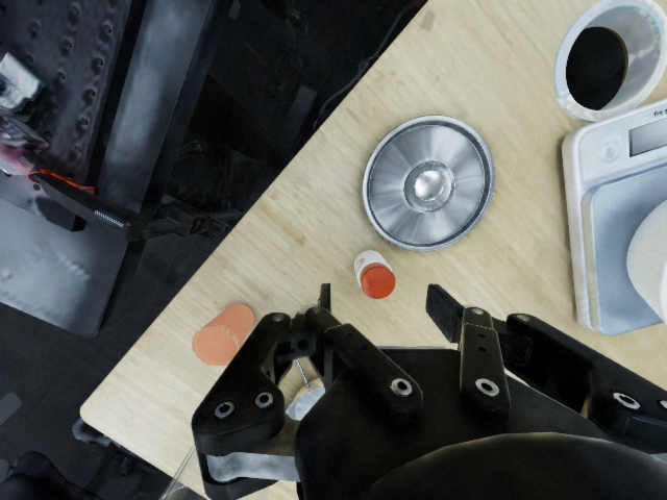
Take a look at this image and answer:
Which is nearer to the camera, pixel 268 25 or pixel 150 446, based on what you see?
pixel 150 446

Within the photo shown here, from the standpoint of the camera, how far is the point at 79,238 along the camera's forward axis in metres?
0.24

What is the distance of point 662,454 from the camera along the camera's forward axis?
0.197 feet

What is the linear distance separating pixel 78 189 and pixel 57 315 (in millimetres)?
168

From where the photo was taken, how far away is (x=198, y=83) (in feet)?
0.73

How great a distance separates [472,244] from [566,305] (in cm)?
12.7

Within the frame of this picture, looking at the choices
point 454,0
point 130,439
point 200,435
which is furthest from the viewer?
point 130,439

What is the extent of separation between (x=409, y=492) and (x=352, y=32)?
1069mm

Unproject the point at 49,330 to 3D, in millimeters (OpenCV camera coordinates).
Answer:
(-1384, 394, 1106)

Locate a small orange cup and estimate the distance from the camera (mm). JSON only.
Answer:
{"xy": [214, 334], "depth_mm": 226}

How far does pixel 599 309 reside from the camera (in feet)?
0.71

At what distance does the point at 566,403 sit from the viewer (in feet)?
0.28

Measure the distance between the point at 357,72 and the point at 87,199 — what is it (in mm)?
932

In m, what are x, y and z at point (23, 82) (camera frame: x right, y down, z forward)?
(-0.253, -0.137, 0.185)

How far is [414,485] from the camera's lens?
0.03 metres

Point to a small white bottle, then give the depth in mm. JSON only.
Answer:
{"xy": [365, 259], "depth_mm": 202}

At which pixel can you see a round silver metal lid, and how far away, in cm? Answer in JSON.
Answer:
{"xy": [423, 195], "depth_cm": 20.2}

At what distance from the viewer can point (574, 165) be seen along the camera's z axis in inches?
7.63

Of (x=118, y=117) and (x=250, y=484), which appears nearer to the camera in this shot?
(x=250, y=484)

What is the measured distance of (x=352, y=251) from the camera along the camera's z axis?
0.759 ft
